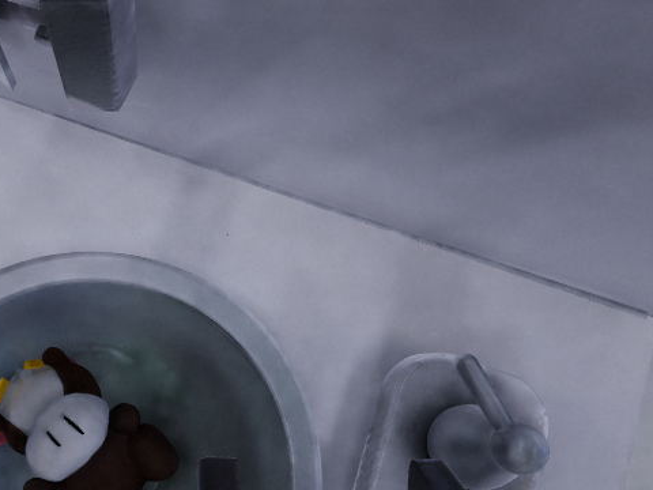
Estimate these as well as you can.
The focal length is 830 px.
Relative to where the jaws point in the wrist view, point (x=297, y=154) is 64 mm up.
In the comparison of point (x=250, y=421) and the tap knob, the gripper's nearest is the tap knob.
In the pointing direction, the distance still to close between the jaws and point (x=297, y=154) is 121 mm.
